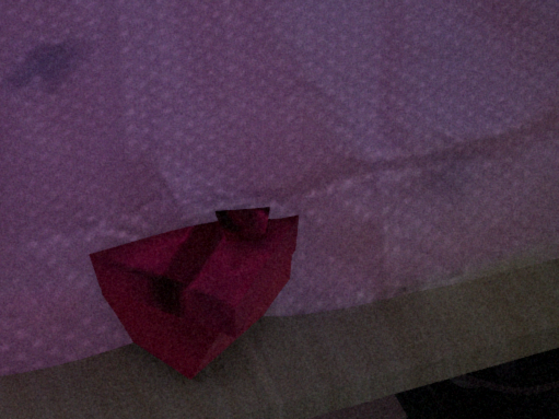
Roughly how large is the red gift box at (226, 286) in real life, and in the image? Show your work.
Real size ≈ 13.1 cm
Edges: (121, 322), (290, 265)
Size in pixels = sqrt((290 - 121)^2 + (322 - 265)^2) = 178 px
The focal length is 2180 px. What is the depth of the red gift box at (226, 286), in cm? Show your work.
Distance from the camera = focal length * real size / size in pixels = 2180 * 13.1 / 178 = 160.4 cm
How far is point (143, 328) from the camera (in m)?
1.585
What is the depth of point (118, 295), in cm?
157.7
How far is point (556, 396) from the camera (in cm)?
256.8
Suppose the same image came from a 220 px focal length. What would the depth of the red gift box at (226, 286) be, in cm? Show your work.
Distance from the camera = focal length * real size / size in pixels = 220 * 13.1 / 178 = 16.2 cm
